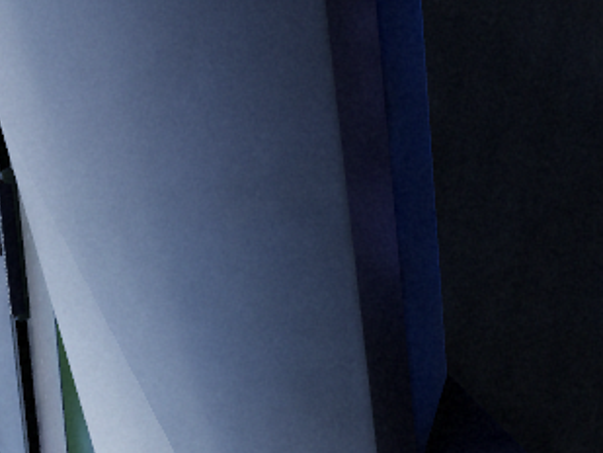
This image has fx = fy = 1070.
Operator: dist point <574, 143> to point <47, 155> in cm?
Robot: 9.4 centimetres
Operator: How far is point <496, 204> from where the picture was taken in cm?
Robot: 13.3 centimetres
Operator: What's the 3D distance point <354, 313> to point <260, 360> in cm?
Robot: 2.6 centimetres
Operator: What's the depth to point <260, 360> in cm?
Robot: 8.6 centimetres
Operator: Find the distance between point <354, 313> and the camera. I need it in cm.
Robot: 6.2 centimetres
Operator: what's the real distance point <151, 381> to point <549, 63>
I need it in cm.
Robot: 6.8 centimetres
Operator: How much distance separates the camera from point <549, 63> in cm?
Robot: 11.9 centimetres
